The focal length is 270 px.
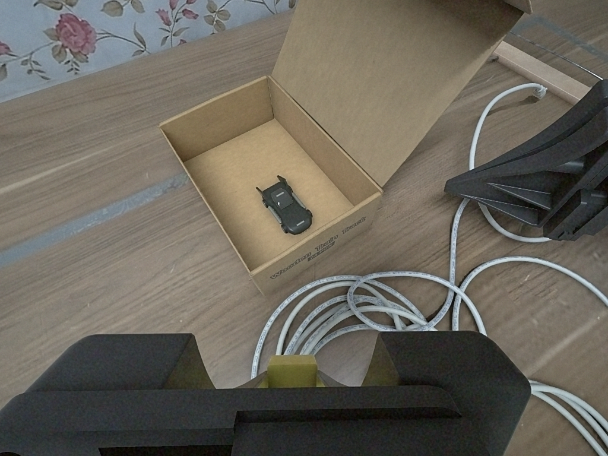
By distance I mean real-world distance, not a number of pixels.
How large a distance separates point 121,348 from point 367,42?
0.889ft

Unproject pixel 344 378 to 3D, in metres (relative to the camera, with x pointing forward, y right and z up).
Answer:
(0.240, 0.035, -0.132)

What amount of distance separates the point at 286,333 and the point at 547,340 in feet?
0.790

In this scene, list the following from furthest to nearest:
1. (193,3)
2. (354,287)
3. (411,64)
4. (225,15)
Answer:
(225,15) → (193,3) → (354,287) → (411,64)

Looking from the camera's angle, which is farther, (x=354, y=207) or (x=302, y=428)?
(x=354, y=207)

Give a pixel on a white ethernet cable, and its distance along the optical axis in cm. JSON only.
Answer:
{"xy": [341, 309], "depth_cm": 25.0}

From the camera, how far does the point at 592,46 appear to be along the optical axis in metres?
0.448

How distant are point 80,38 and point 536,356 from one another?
668 mm

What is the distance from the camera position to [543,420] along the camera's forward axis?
22.6cm

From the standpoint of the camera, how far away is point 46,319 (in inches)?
10.40

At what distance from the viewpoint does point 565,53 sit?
441mm

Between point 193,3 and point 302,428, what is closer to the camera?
point 302,428

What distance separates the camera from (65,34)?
0.378 m

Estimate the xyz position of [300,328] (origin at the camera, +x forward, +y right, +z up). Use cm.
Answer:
(24.7, -0.3, -9.0)

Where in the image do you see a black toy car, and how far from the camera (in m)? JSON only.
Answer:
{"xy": [281, 199], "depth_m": 0.297}

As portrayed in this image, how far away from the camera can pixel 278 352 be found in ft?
0.787

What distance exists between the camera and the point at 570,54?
0.438m

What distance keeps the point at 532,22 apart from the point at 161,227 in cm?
68.6

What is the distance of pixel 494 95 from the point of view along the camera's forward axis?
1.305ft
